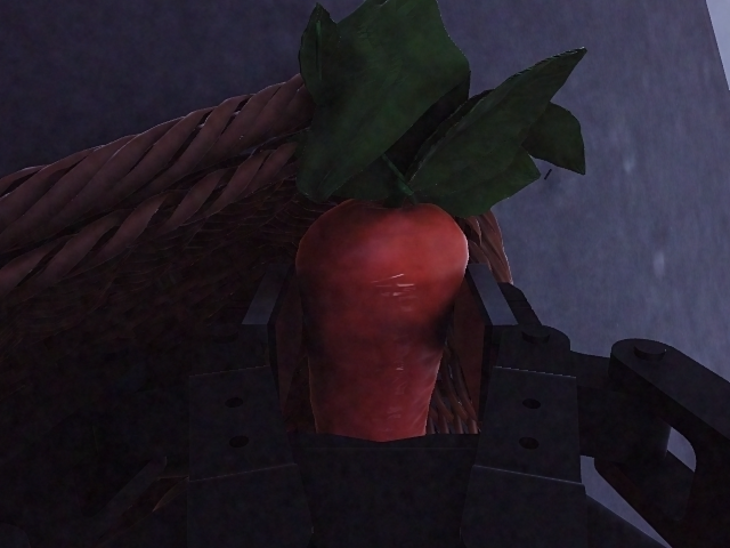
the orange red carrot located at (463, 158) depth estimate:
13 cm.
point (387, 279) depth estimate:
13 cm.
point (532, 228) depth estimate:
29 cm.
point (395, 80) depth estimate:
12 cm.
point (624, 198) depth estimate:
36 cm.
